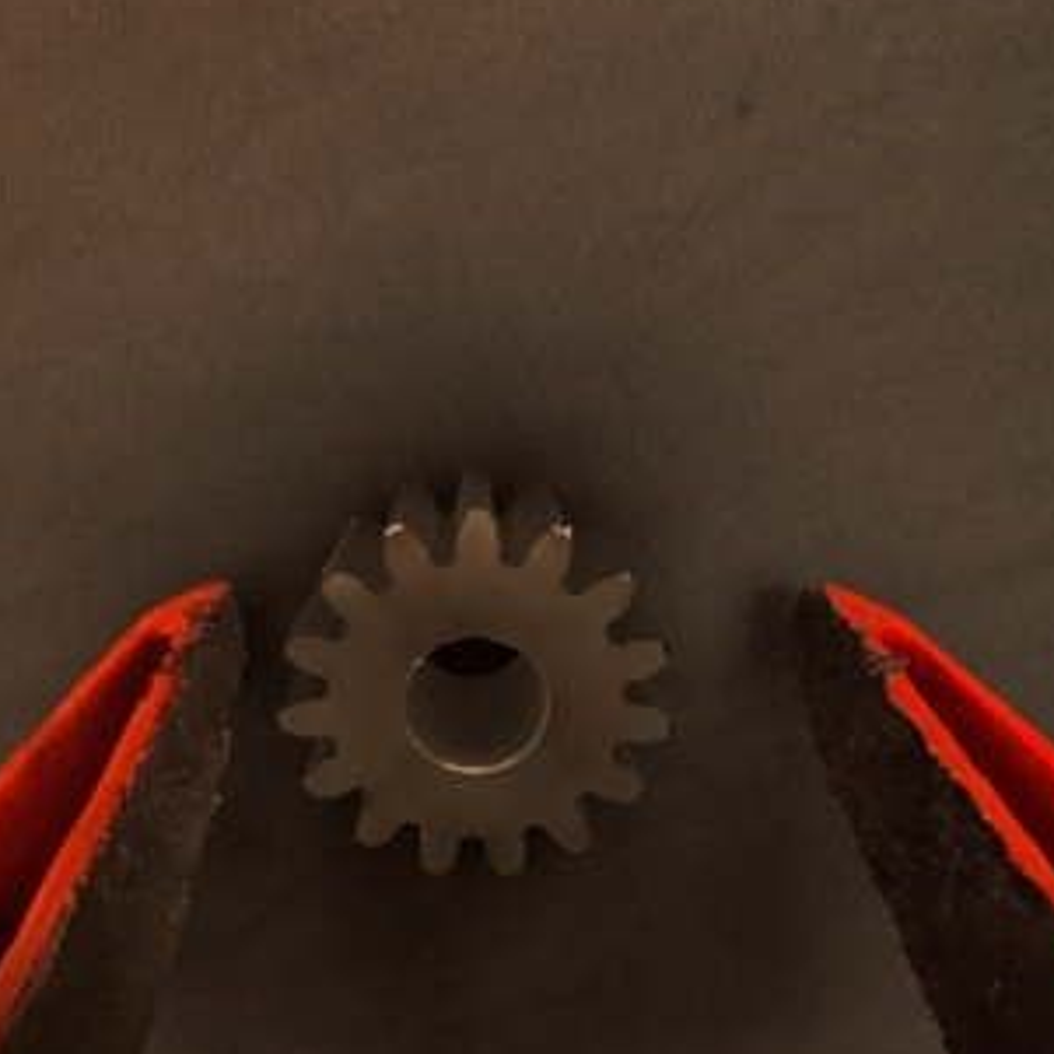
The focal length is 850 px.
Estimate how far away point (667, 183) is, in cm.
10.1
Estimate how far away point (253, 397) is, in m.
0.108
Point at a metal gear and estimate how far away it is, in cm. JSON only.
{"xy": [586, 719], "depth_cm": 9.0}
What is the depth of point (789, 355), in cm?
10.5
